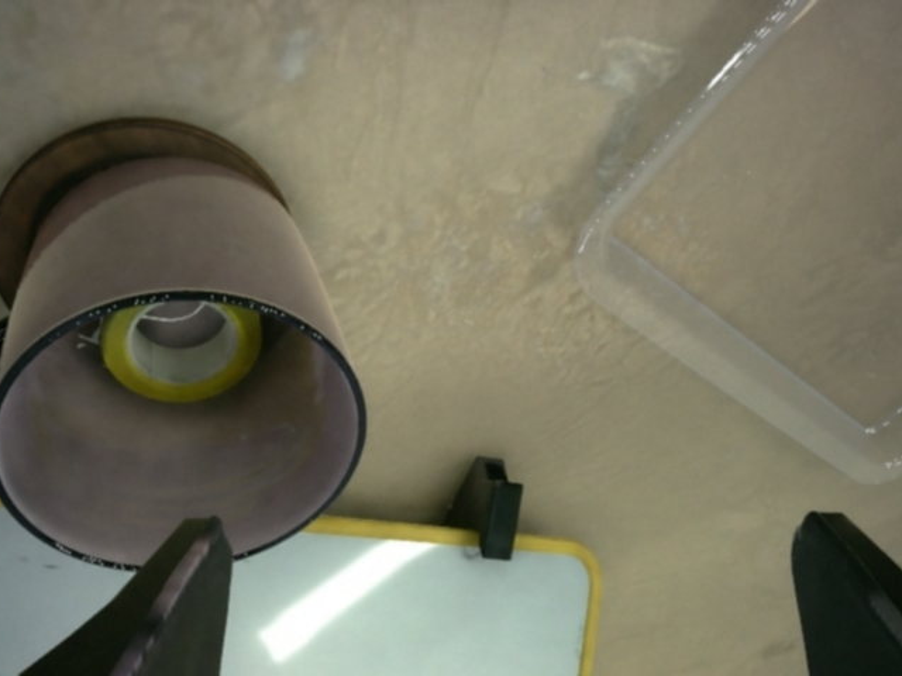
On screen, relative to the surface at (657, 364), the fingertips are lower.
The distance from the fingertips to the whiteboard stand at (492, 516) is 0.221 metres.
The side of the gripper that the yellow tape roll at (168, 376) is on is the left.
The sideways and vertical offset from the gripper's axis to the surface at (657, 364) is 0.071 metres right and 0.047 metres down.
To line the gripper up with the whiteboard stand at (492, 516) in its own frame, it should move 0.001 metres right and 0.097 metres down.
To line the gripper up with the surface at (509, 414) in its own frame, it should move 0.009 metres right and 0.064 metres down.
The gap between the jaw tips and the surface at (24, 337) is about 0.130 metres.
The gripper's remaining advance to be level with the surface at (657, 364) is 0.239 metres.
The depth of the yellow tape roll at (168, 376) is 0.290 metres.
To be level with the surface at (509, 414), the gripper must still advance 0.224 metres.
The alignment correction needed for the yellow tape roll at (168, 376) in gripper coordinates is 0.101 metres left and 0.017 metres down.
